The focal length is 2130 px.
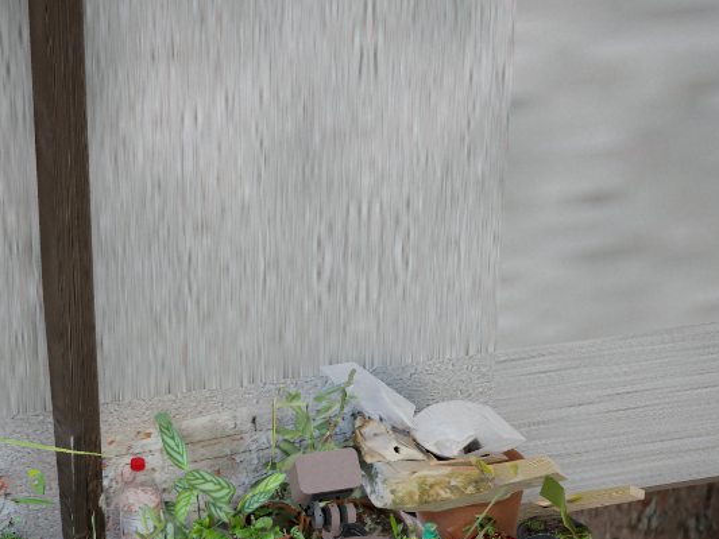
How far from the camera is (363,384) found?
4420 millimetres

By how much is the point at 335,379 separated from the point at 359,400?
0.070 meters

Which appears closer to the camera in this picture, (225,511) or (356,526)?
(356,526)

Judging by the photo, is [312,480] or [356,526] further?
[356,526]

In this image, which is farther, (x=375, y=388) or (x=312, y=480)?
(x=375, y=388)

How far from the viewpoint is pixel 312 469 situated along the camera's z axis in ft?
11.639

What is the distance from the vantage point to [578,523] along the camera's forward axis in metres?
4.585

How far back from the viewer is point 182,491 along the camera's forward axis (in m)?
4.390

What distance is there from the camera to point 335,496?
3.572 metres

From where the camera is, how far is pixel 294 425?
4491mm

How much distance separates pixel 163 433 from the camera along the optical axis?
4.474 metres

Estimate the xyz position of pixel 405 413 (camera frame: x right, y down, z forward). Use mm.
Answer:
(95, 297, 4406)

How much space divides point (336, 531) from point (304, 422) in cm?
95.1

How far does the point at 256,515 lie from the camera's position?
4.641 m

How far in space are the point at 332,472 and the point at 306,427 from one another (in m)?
0.828

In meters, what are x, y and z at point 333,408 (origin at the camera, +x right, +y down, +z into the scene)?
(-0.054, 0.292, 4.471)

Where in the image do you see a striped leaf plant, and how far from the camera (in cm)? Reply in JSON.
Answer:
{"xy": [205, 483], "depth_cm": 440.0}

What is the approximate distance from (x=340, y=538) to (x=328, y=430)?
85.6 cm
